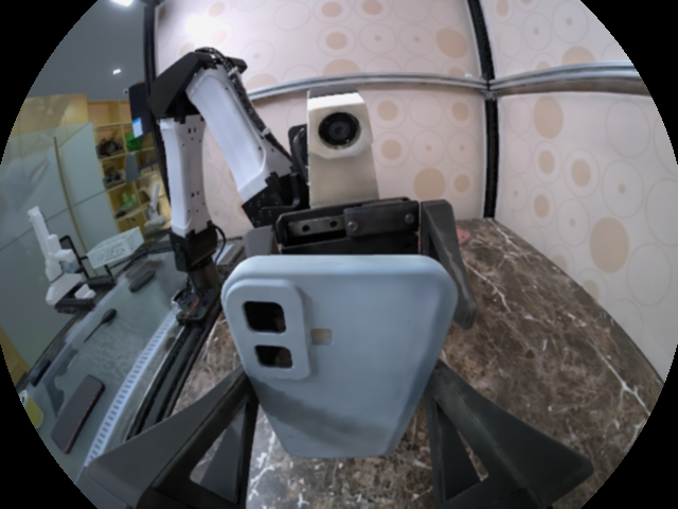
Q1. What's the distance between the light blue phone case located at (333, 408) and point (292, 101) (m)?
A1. 0.679 metres.

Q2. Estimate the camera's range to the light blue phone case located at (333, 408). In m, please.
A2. 0.091 metres.

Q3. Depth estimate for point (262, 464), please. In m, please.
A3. 0.170 metres.

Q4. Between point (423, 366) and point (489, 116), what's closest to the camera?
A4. Point (423, 366).

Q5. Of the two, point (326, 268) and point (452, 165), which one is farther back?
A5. Point (452, 165).

